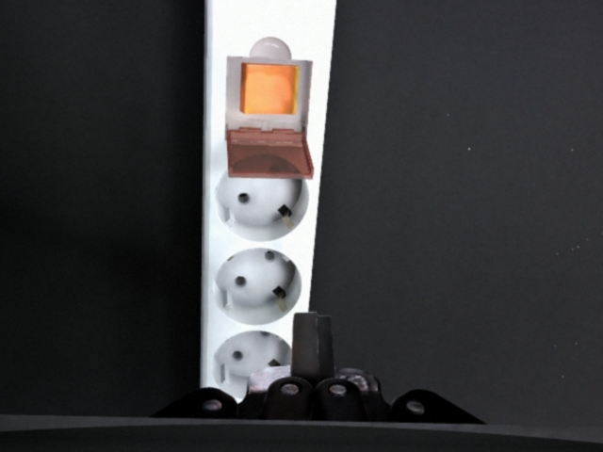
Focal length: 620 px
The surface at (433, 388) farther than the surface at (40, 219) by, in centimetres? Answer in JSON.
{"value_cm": 7.5}
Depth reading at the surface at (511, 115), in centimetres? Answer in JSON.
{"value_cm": 30.3}
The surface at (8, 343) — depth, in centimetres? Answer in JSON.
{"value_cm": 31.4}
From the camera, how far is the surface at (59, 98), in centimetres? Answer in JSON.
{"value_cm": 27.0}
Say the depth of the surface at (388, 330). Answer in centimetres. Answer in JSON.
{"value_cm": 34.4}
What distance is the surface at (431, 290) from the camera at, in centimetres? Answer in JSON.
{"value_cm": 33.7}
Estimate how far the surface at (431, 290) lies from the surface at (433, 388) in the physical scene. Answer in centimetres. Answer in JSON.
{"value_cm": 6.7}
